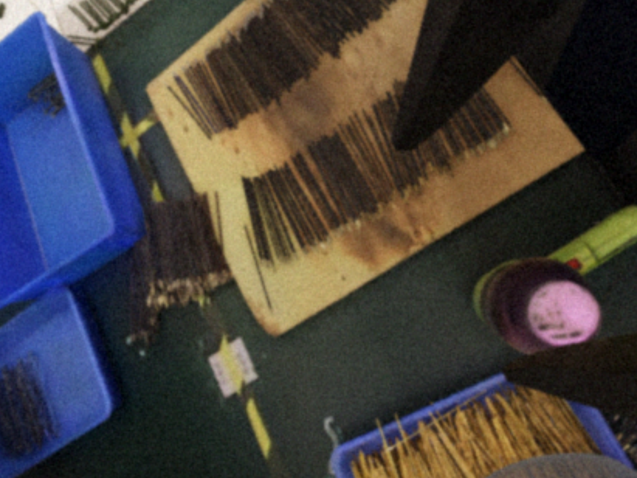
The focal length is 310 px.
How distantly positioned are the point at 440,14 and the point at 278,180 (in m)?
0.380

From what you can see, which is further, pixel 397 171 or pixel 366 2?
pixel 366 2

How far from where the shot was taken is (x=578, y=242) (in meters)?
0.229

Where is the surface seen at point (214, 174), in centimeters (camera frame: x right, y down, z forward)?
(-13.3, -8.7, 50.4)

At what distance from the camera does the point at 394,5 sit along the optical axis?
1.405 ft

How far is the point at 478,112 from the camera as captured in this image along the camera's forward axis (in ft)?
1.166

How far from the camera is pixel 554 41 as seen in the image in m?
0.539

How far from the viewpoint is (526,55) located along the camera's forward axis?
543mm

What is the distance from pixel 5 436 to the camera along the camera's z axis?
61.8 centimetres

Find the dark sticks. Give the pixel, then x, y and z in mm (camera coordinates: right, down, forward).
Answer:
(144, 278), at (-244, 67, 529)

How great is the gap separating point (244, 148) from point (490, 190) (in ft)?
1.125

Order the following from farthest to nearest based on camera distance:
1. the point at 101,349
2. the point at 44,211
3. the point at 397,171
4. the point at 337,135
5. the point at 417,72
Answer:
the point at 44,211, the point at 101,349, the point at 337,135, the point at 397,171, the point at 417,72

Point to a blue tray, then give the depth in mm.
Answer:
(79,363), 575 mm

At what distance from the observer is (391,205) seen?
0.382m

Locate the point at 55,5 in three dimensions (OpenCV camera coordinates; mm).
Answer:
(-448, -413, 737)

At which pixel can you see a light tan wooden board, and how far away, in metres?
(509, 174), 0.327 metres

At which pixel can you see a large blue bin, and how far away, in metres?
(37, 210), 0.674 metres

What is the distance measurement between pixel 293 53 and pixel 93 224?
0.428 meters

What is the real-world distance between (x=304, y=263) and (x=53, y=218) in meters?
0.492

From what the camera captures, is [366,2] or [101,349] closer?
[366,2]

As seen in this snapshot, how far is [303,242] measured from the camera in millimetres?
421
